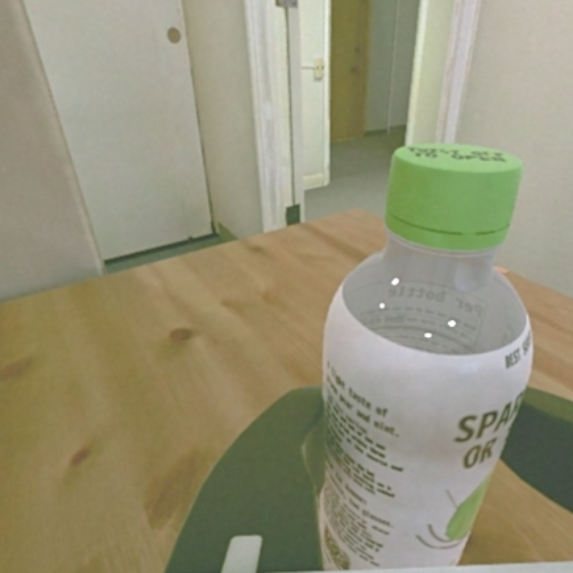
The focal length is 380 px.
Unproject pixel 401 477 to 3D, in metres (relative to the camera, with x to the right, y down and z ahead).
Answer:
(0.032, 0.052, 0.103)

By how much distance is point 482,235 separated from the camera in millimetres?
79

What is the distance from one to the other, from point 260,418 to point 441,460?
0.050 meters

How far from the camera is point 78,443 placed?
1.056 feet

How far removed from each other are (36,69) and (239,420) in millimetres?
448

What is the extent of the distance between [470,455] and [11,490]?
1.060 feet

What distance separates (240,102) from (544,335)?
1.612 metres

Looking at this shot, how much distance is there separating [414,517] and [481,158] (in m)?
0.102

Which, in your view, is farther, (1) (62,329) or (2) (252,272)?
(2) (252,272)

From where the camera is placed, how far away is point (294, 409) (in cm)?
11.4

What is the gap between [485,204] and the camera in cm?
7.5

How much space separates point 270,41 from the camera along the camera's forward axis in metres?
1.385

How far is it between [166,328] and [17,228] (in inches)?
9.49

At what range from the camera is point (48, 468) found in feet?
1.002

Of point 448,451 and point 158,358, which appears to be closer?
point 448,451

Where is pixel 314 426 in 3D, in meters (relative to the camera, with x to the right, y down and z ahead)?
(0.008, 0.038, 0.105)

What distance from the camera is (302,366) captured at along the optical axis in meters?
0.375

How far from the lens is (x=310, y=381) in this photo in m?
0.358

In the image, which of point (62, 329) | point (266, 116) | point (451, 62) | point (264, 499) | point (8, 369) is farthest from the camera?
point (266, 116)

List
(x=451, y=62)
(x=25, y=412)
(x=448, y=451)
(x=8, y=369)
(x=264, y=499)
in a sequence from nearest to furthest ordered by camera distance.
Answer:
(x=264, y=499) → (x=448, y=451) → (x=25, y=412) → (x=8, y=369) → (x=451, y=62)

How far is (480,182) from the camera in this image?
0.073m

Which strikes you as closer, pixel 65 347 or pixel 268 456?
pixel 268 456

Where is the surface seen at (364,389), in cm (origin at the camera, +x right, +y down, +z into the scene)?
(2.0, 2.6, 9.5)
